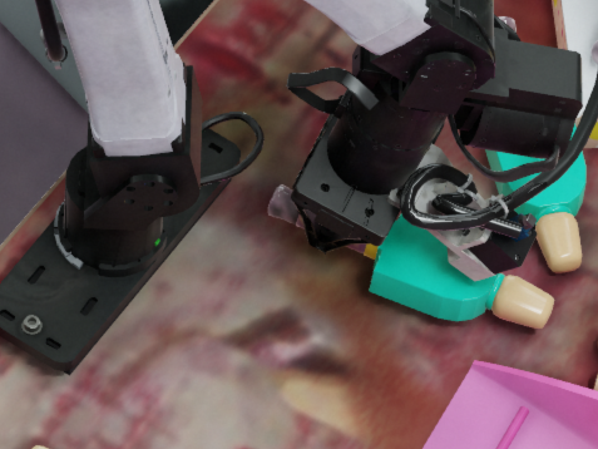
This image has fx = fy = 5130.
Input: Who is nearer to the camera, point 5,177 or point 319,128?
a) point 5,177
b) point 319,128
Output: b) point 319,128
Input: i need the depth for point 562,138
a) 8.66 m
b) 3.10 m
c) 5.18 m
Output: b) 3.10 m
Input: Can you tell if point 177,156 is more than 6 m away from the camera?
a) No
b) Yes
Output: a) No
Input: distance from camera to point 33,237?
a) 4.91 m
b) 7.38 m
c) 3.26 m
Output: c) 3.26 m
Input: how far away is point 574,85 from the camera in this shot
a) 5.02 m
b) 3.08 m
Output: b) 3.08 m
Input: Point 206,65 and point 33,237: distance?
a) 0.25 m
b) 0.17 m
c) 0.08 m
d) 0.12 m
Output: b) 0.17 m
